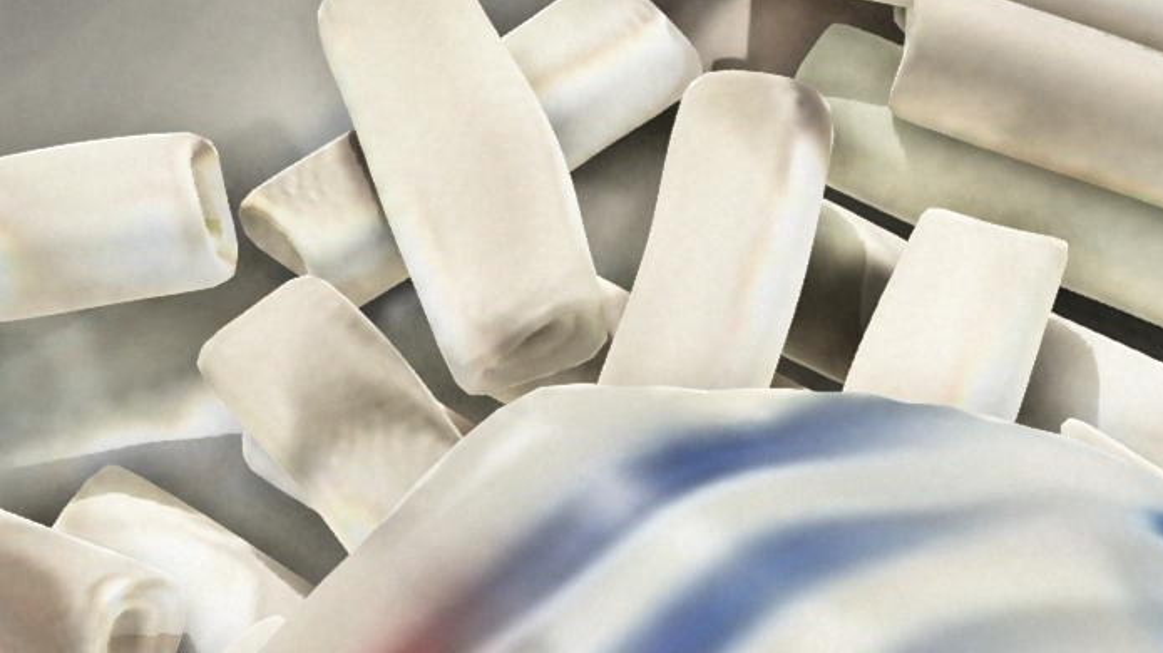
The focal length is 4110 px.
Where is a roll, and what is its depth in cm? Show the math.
Pixel: (425, 123)
Edges: (378, 195), (551, 129)
Apparent size = sqrt((551 - 378)^2 + (195 - 129)^2) = 185 px
Actual size ≈ 2.2 cm
Depth = focal length * actual size / apparent size = 4110 * 2.2 / 185 = 48.9 cm
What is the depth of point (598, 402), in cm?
44.4
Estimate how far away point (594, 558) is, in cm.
43.2
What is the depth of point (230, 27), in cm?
53.5
